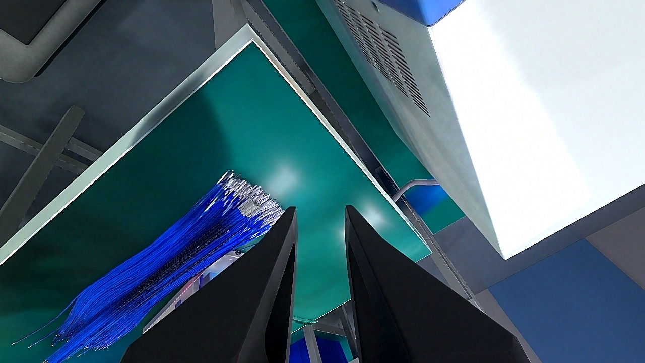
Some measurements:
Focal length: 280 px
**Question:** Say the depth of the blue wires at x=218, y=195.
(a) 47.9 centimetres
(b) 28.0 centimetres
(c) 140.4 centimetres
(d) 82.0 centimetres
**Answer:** (b) 28.0 centimetres

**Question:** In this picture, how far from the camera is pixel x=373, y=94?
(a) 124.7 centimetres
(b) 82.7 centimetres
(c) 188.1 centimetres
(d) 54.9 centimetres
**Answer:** (d) 54.9 centimetres

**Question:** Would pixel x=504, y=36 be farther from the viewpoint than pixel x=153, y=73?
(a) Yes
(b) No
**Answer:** (b) No

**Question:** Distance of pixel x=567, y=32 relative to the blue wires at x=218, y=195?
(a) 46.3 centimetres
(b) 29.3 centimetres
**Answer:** (b) 29.3 centimetres

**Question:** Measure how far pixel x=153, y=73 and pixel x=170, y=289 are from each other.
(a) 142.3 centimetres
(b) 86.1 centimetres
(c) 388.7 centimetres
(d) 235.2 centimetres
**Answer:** (b) 86.1 centimetres

